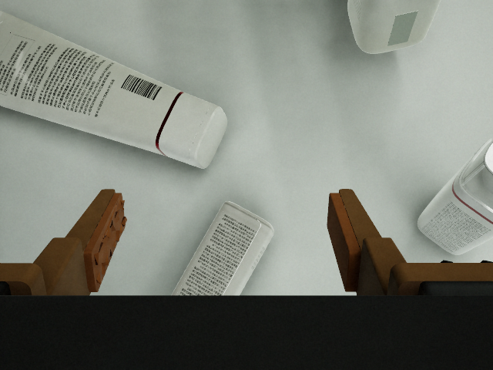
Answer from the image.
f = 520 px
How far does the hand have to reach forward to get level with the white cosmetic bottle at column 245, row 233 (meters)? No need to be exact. 0.08
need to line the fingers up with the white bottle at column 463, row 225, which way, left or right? right
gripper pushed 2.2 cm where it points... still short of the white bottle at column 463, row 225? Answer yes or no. Yes
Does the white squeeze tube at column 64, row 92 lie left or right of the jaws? left
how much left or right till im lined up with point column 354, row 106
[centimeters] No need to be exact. right 7
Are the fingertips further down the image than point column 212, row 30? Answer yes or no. Yes
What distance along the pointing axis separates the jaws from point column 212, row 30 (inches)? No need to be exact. 8
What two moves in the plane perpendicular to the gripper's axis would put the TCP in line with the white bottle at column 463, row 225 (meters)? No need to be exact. right 0.10 and down 0.03
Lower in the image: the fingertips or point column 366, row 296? Point column 366, row 296
